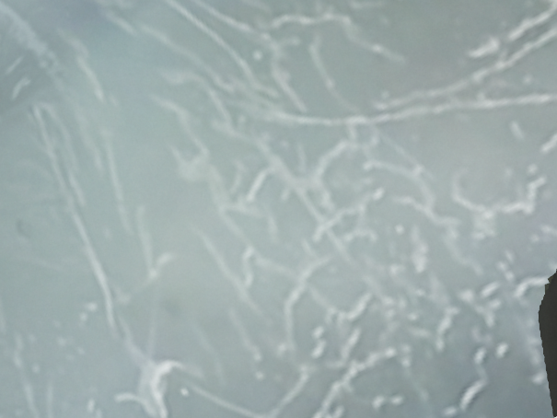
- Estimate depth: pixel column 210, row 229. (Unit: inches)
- I'd estimate 11.8 in.
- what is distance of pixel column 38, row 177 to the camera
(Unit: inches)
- About 12.9 in from the camera.
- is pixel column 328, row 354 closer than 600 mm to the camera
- yes
